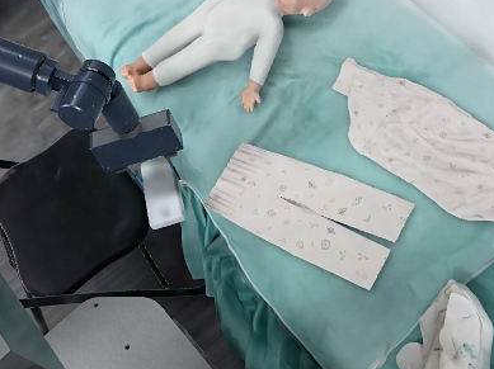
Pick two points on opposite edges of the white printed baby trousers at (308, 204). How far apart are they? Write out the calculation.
Physical size ≈ 18.3 cm
Edges: (287, 250), (325, 170)
Size in the image = √((325 - 287)² + (250 - 170)²) = 89 px
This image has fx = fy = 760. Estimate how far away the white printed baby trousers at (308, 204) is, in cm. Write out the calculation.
Distance from the camera = focal length · physical size / size in the image = 760 · 18.3 / 89 = 156.3 cm
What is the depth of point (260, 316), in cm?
154.5
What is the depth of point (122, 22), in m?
1.87
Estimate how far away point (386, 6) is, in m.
1.69
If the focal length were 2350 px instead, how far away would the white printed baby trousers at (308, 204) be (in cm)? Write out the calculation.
Distance from the camera = focal length · physical size / size in the image = 2350 · 18.3 / 89 = 483.2 cm
